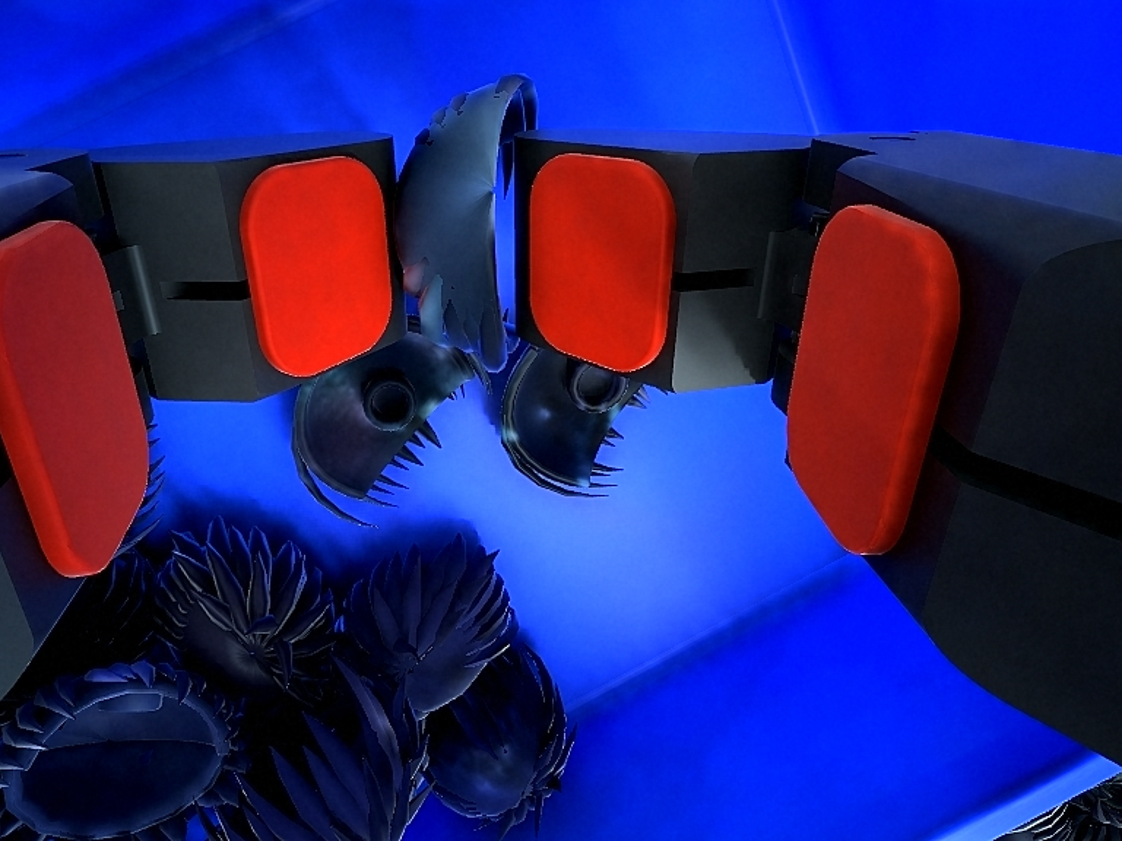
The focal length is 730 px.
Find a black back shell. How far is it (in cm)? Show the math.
Pixel: (465, 259)
Endpoints: (450, 347), (471, 92)
Size in pixels = sqrt((471 - 450)^2 + (347 - 92)^2) = 256 px
Physical size: about 4.6 cm
Distance from the camera = focal length * physical size / size in pixels = 730 * 4.6 / 256 = 13.1 cm
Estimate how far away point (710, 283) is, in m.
0.118
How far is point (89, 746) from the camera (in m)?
0.194
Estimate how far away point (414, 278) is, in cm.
13.3
